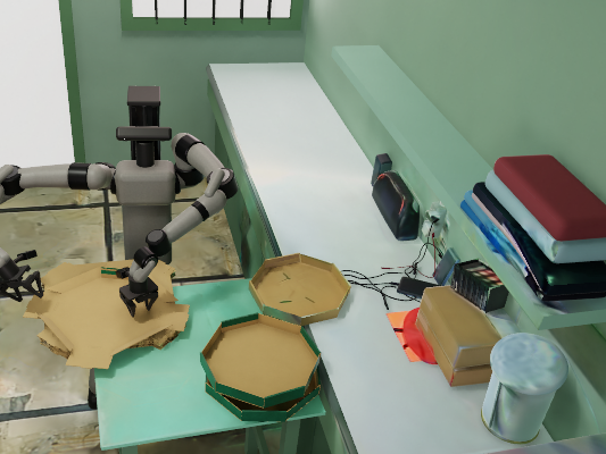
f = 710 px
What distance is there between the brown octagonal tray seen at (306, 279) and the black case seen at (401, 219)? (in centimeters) 46
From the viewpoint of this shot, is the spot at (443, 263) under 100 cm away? Nope.
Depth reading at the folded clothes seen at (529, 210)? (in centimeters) 168
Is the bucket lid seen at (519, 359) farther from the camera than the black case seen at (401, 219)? Nope.
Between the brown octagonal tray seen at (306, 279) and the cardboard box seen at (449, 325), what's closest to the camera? cardboard box
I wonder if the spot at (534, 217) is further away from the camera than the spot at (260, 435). Nope.
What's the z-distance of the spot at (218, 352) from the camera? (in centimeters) 206
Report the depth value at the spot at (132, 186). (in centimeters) 235
